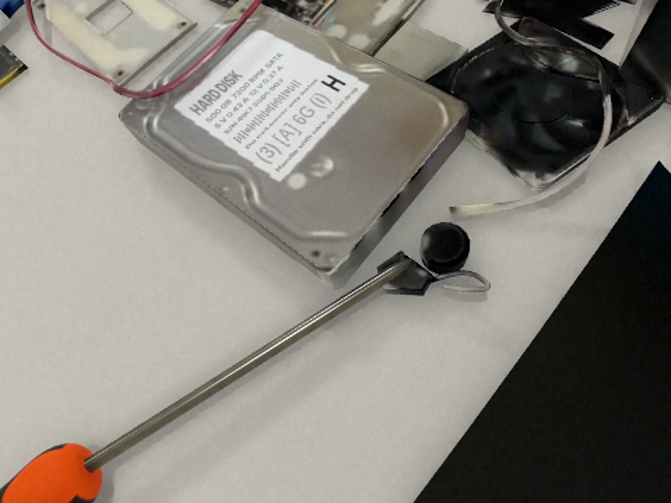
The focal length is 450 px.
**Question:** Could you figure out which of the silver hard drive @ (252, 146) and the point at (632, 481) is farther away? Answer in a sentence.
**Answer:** The silver hard drive @ (252, 146) lies farther out.

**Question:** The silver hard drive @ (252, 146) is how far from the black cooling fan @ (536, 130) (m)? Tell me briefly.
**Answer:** Approximately 0.133 m.

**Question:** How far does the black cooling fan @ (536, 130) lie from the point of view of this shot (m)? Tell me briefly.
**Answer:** 0.211 m.

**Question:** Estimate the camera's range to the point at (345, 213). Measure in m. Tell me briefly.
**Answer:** 0.191 m or so.

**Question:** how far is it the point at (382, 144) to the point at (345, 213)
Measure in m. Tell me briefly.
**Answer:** Around 0.037 m, point to point.

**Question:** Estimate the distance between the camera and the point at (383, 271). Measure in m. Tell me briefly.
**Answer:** About 0.189 m from the camera.

